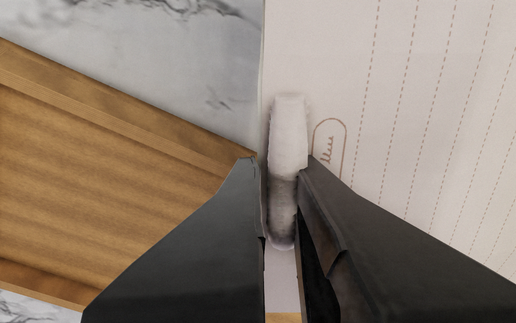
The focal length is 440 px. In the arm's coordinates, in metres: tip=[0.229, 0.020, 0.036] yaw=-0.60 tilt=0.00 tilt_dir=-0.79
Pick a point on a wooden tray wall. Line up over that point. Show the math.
Wooden tray wall: pixel (178, 145)
Spot straight below the gripper: (272, 34)
Offset right in the image ~ -0.047 m
Offset up in the image ~ -0.049 m
Image right, in the arm's axes = (cos(yaw), sin(yaw)) = (cos(-0.60), sin(-0.60)) = (0.825, -0.565)
Image up, in the arm's axes = (-sin(yaw), cos(yaw)) = (0.565, 0.825)
Move = offset right * image right + offset up * image up = -0.047 * (0.825, -0.565) + (-0.049) * (0.565, 0.825) = (-0.066, -0.014) m
Goal = tip + move = (0.229, 0.020) + (-0.066, -0.014) = (0.163, 0.006) m
Distance to move = sqrt((-0.066)**2 + (-0.014)**2) = 0.067 m
Lined up to begin with (within 0.02 m)? 0.067 >= 0.02, so no
